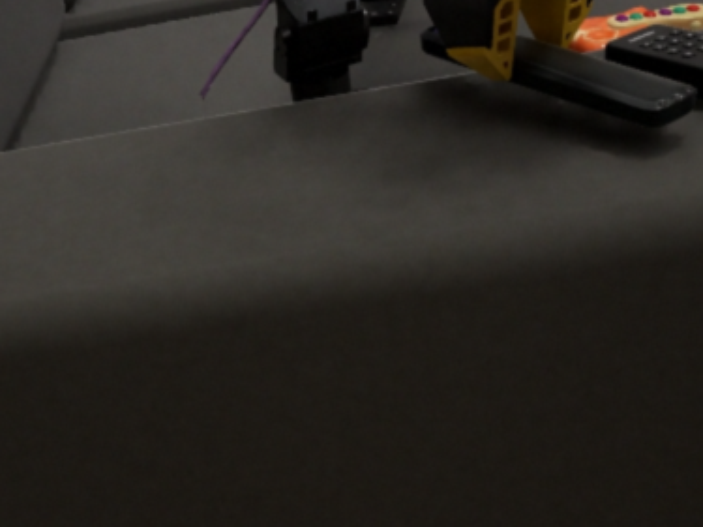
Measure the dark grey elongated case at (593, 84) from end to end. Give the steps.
Actual size ≈ 11.3 cm
Edges: (513, 60), (687, 112)
Apparent size = √((687 − 513)² + (112 − 60)²) = 182 px
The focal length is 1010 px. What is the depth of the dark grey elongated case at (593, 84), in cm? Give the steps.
Distance from the camera = focal length × actual size / apparent size = 1010 × 11.3 / 182 = 62.7 cm
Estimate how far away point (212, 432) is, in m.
0.588
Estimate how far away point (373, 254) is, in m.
0.539
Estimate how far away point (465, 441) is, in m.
0.591
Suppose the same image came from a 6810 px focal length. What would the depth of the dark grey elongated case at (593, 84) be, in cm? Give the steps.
Distance from the camera = focal length × actual size / apparent size = 6810 × 11.3 / 182 = 422.8 cm
